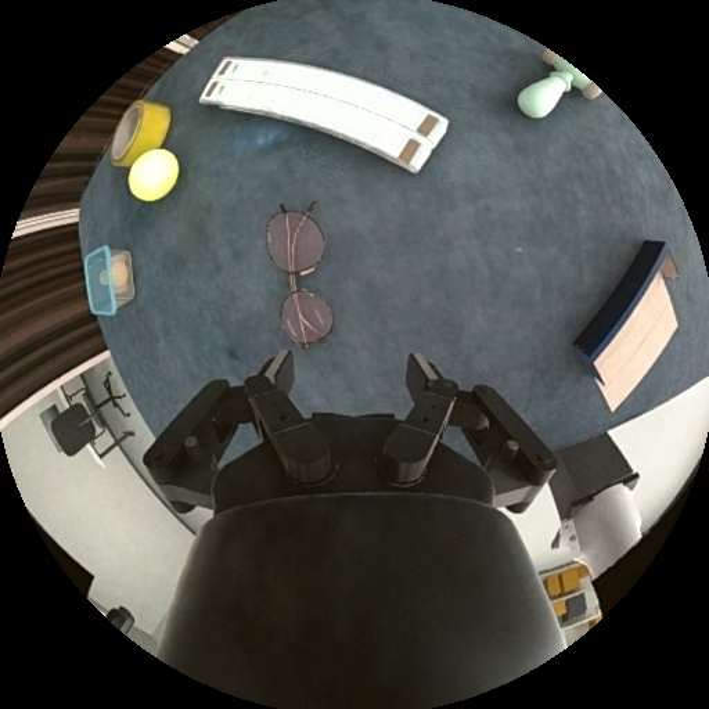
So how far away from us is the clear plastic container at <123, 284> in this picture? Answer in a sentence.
It's about 29.2 centimetres away.
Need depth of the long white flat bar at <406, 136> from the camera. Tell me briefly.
Roughly 14.8 centimetres from the viewpoint.
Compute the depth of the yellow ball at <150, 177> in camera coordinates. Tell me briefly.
About 17.5 centimetres from the camera.
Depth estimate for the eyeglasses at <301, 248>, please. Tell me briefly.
Roughly 21.1 centimetres.
